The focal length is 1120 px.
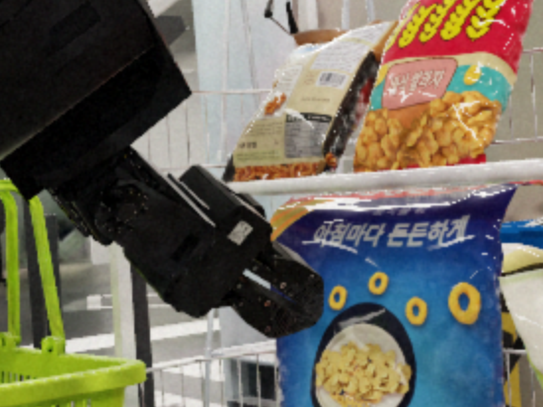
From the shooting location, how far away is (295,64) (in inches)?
43.35

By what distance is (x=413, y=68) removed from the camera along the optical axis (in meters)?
0.965

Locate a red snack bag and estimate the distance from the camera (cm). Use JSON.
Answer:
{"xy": [433, 105], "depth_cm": 92.5}

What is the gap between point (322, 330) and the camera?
100.1 cm

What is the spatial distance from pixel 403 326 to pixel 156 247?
36.5 centimetres

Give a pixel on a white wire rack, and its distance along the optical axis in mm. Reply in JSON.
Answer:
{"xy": [405, 178], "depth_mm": 748}

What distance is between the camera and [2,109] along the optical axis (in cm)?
54.2

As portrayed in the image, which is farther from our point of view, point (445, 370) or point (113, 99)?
point (445, 370)

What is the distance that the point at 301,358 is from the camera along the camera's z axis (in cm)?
101.7

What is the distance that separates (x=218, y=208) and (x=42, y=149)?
0.139m

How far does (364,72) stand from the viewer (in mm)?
1061

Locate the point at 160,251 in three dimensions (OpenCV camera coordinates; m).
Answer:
(-0.063, 0.028, 0.642)

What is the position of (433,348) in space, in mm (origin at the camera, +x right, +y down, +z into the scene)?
(133, 120, 933)

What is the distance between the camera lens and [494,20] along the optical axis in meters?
0.931

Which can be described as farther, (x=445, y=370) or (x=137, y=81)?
(x=445, y=370)

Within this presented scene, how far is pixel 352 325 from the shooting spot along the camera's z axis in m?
0.980

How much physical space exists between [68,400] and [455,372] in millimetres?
340

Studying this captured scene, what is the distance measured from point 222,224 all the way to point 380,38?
1.445 ft
